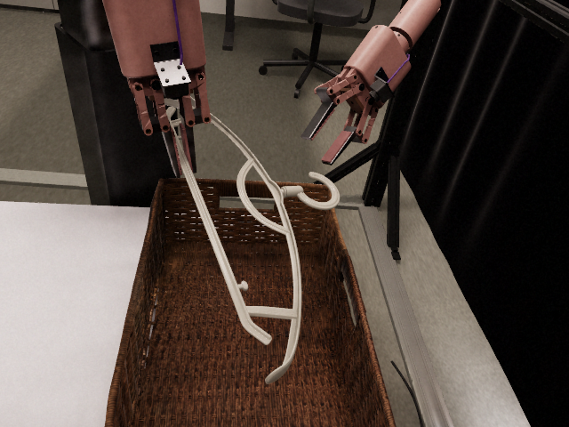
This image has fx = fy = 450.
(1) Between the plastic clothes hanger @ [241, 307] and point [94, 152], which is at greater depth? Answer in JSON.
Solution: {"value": "point [94, 152]"}
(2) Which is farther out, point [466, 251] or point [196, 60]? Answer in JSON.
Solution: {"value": "point [466, 251]"}
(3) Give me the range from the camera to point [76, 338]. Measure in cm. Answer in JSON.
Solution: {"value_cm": 58.0}
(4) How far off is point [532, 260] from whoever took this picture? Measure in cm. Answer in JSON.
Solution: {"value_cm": 126.1}
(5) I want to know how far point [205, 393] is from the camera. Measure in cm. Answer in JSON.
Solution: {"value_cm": 53.2}
